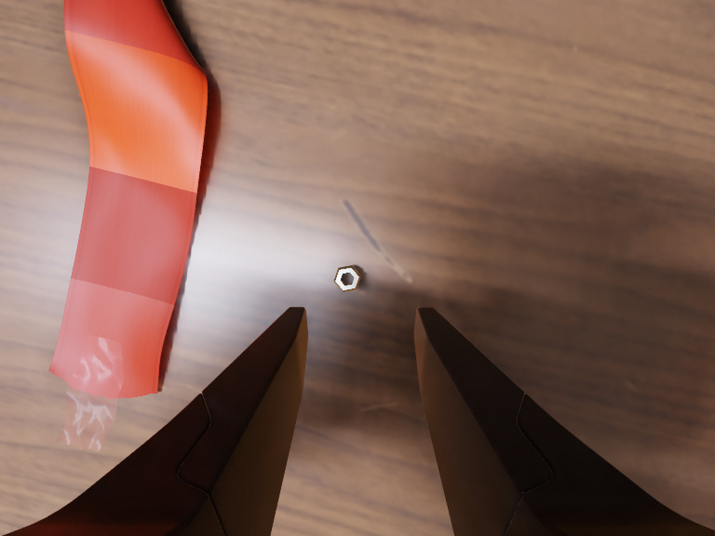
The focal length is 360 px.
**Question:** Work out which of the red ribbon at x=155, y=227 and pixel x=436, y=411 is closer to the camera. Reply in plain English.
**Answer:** Between the red ribbon at x=155, y=227 and pixel x=436, y=411, the lens is nearest to pixel x=436, y=411.

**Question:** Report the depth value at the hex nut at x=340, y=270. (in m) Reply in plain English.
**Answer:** Along the camera's viewing axis, the hex nut at x=340, y=270 is 0.125 metres out.

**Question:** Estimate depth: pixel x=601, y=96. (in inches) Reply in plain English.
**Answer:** Pixel x=601, y=96 has a depth from the camera of 4.9 inches.

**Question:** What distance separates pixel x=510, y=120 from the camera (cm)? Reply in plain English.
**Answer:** In this image, the depth of pixel x=510, y=120 is roughly 12.6 centimetres.

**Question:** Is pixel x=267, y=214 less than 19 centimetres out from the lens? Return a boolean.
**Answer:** True

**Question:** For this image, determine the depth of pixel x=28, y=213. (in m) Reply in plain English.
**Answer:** Pixel x=28, y=213 lies at roughly 0.130 metres from the camera.

